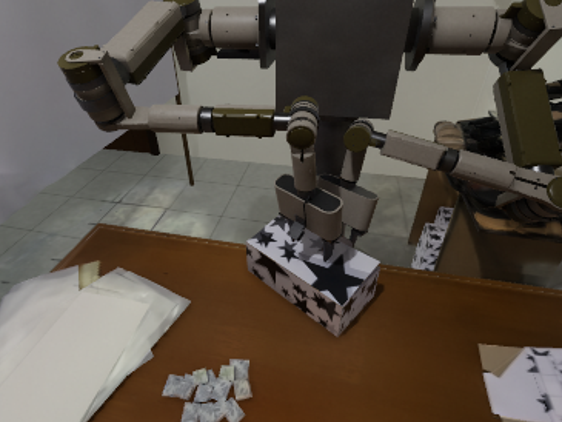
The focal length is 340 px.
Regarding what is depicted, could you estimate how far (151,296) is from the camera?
0.80 metres

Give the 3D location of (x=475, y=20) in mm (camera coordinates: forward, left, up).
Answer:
(676, -382, 380)

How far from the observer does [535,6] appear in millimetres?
631

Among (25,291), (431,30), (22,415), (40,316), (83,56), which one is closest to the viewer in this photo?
(83,56)

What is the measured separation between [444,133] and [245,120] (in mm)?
1154

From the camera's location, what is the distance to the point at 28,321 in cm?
73.9

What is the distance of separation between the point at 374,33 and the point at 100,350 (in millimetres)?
853

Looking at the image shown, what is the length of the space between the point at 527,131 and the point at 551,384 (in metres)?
0.47

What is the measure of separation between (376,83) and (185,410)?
75.0 cm

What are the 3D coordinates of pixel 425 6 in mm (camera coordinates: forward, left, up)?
(653, -278, 398)

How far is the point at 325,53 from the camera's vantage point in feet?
2.35

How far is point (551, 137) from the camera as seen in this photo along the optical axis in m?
0.69

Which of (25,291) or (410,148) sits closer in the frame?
(410,148)

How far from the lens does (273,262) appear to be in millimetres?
778

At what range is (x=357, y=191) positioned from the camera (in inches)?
30.65

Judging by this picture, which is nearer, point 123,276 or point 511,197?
point 511,197

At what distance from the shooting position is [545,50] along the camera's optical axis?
671 mm

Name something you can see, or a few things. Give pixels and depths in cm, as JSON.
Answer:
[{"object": "white paper sheets", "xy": [66, 359], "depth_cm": 65.8}]
